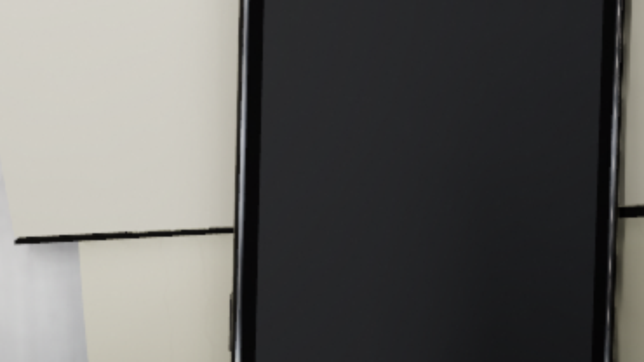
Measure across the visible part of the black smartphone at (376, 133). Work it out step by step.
Real size ≈ 7.8 cm
Opposite edges: (236, 129), (621, 140)
Apparent size = √((621 - 236)² + (140 - 129)²) = 385 px
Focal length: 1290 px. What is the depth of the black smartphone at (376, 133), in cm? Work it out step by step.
Distance from the camera = focal length × real size / apparent size = 1290 × 7.8 / 385 = 26.1 cm
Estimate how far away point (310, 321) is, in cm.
26.3
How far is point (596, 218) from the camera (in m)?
0.262
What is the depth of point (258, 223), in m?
0.262
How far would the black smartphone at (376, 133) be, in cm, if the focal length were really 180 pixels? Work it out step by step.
Distance from the camera = focal length × real size / apparent size = 180 × 7.8 / 385 = 3.6 cm
